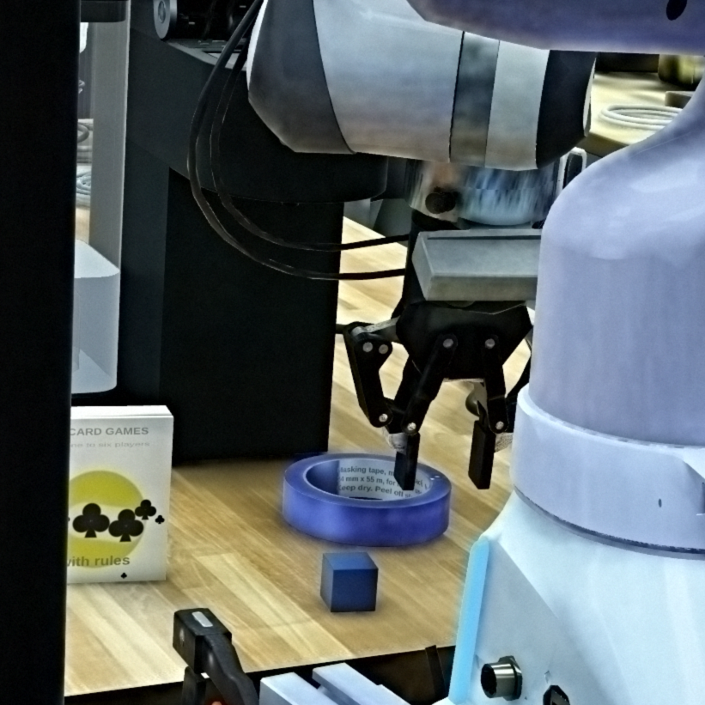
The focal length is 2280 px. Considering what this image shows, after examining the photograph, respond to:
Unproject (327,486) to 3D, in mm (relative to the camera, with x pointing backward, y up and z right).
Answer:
(-1427, -84, -16)

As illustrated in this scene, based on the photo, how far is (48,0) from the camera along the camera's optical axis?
60.7 cm

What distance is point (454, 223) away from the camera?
129.2cm

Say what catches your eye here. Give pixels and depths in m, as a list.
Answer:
- coiled white cable (610, 117): 2.394 m
- blue cube (348, 578): 1.245 m
- blue tape roll (318, 505): 1.355 m

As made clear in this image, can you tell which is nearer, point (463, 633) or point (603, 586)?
point (603, 586)

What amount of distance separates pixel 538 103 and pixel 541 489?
342 mm

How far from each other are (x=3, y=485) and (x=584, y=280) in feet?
0.94

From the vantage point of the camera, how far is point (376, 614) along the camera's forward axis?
1252mm

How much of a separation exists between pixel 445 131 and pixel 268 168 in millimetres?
181

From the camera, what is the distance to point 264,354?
4.845ft

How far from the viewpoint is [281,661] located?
1181 millimetres

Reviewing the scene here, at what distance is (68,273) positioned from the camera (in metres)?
0.63

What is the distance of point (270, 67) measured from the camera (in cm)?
117.6

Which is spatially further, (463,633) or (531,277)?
(531,277)

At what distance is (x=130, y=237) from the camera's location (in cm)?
149.6

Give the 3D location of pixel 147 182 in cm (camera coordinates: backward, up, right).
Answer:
(-145.8, 10.9, -13.2)

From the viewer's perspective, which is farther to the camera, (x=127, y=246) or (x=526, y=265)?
(x=127, y=246)

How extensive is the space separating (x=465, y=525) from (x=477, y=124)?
31.9 centimetres
